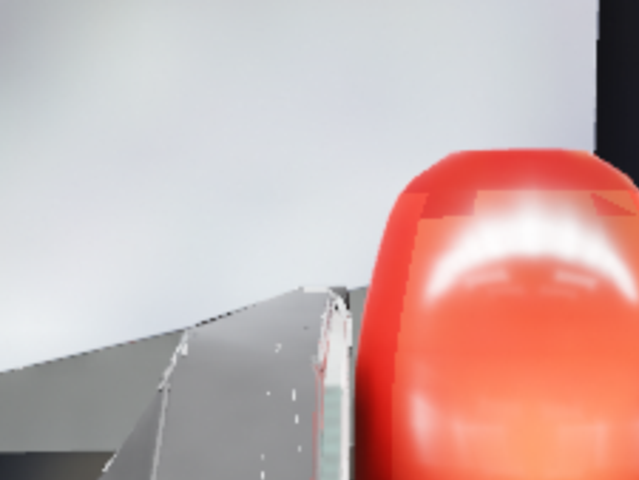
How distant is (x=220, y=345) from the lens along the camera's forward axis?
0.079 m

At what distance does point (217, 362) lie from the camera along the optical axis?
0.074 m

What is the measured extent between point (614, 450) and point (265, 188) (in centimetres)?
12.2

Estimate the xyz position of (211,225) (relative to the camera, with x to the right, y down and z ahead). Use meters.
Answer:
(-0.014, -0.002, 0.203)

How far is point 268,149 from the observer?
7.93 inches

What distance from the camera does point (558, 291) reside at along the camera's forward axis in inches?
3.29

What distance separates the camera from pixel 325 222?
20.3 centimetres

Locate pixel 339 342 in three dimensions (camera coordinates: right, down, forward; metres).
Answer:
(0.001, 0.006, 0.087)

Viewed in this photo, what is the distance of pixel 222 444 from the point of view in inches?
2.65

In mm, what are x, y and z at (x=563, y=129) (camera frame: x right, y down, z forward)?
(32, -15, 201)

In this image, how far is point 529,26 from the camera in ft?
0.651

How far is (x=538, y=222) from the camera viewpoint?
85mm

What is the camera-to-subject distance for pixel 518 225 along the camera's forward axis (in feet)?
0.280
